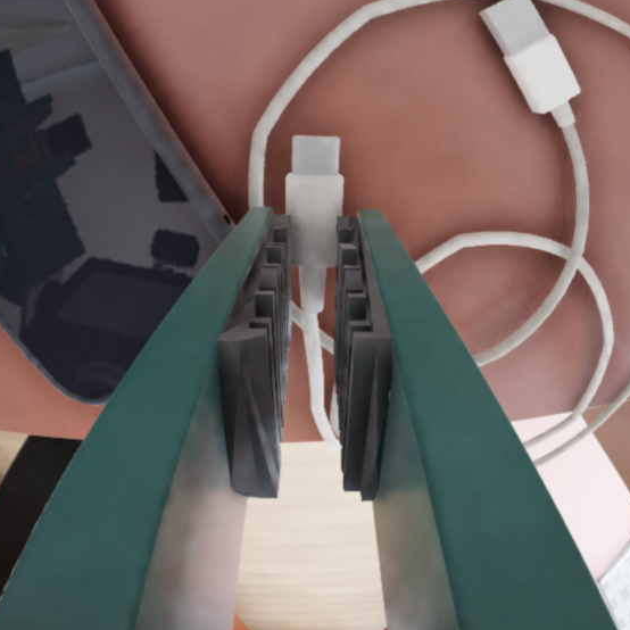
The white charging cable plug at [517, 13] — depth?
It's about 6.7 cm away.
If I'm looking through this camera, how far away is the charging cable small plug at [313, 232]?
It's 7.4 cm away.
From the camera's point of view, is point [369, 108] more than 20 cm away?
no
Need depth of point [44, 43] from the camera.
It's about 6.6 cm away.
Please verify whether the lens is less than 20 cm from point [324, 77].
yes
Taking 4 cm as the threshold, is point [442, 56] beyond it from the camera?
yes
